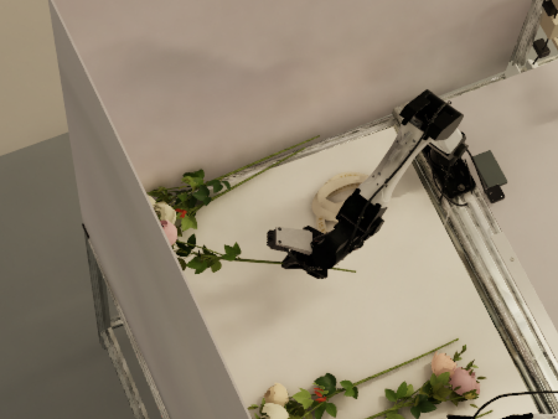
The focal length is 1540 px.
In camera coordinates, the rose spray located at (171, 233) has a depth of 321 cm.
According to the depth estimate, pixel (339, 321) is 336 cm from the camera.
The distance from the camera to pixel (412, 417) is 328 cm.
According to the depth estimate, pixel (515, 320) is 337 cm from the camera.
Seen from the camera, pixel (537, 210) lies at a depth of 349 cm.
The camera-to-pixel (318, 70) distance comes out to 329 cm.
